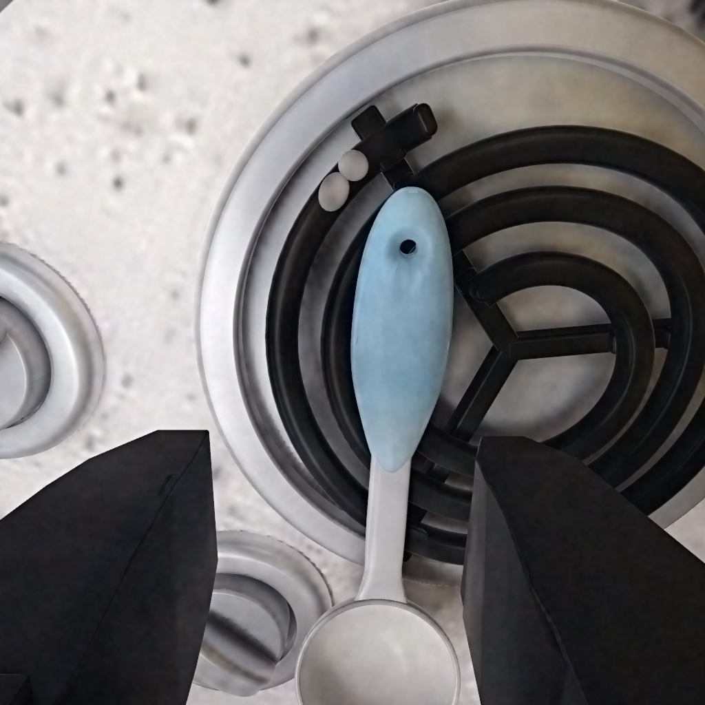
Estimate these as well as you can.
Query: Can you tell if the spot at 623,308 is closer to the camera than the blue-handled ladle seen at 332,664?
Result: Yes
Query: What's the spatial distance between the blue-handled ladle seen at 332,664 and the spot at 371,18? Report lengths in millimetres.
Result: 146 millimetres
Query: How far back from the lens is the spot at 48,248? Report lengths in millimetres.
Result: 121 millimetres
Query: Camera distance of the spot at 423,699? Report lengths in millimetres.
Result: 130 millimetres
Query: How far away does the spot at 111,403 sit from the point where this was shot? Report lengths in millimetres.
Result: 133 millimetres
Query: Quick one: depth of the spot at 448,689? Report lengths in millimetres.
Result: 126 millimetres
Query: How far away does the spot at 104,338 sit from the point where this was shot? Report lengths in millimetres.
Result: 128 millimetres
